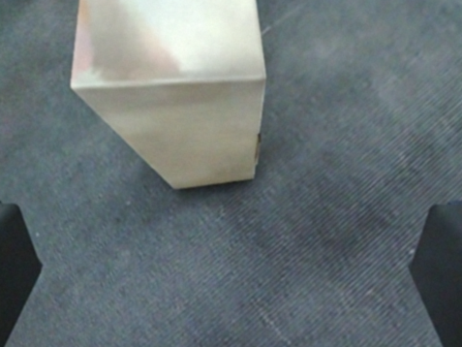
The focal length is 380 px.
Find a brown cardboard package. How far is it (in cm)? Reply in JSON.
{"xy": [161, 79], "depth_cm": 10.7}
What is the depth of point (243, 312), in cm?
23.0
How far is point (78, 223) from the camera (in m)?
0.24
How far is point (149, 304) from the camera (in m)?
0.23
